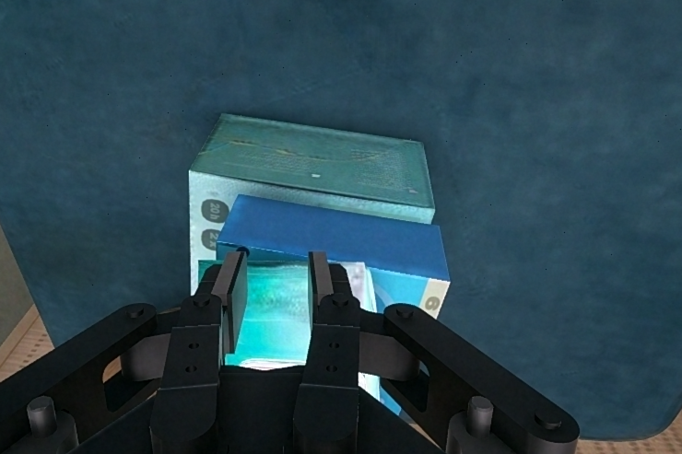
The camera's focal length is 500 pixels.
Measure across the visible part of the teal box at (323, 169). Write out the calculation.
Actual size ≈ 18.2 cm
Opposite edges: (190, 209), (417, 141)
Size in pixels = √((417 - 190)² + (209 - 141)²) = 237 px
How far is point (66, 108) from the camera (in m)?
0.414
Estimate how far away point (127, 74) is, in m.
0.391
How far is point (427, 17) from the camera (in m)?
0.342
